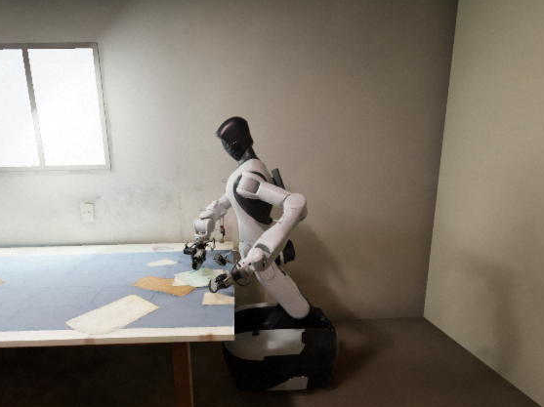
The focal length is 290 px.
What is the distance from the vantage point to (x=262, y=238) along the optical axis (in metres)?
1.265

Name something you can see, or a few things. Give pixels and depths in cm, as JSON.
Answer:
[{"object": "blue fabric sheet", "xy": [70, 294], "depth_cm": 120.4}]

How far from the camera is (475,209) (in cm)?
222.2

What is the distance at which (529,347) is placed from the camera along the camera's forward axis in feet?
5.886

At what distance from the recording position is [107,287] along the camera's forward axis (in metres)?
1.296

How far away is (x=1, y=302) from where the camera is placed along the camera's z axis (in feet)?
3.608

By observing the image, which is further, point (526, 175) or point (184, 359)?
point (526, 175)

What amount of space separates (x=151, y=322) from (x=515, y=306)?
2.118 metres

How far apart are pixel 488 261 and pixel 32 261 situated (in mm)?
3054

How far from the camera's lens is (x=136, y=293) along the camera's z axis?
1238 millimetres

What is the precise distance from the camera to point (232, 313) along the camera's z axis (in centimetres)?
107.7

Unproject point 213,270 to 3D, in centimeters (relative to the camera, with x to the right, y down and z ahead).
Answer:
(-34.5, 38.2, 155.8)

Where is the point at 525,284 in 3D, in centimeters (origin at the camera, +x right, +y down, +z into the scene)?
(145.0, 48.5, 184.2)

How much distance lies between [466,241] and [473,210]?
0.234 meters

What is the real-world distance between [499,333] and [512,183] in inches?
37.48

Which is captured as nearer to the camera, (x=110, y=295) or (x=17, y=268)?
(x=110, y=295)

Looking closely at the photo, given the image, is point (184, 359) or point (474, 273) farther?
point (474, 273)

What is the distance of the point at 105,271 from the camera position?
4.980 ft
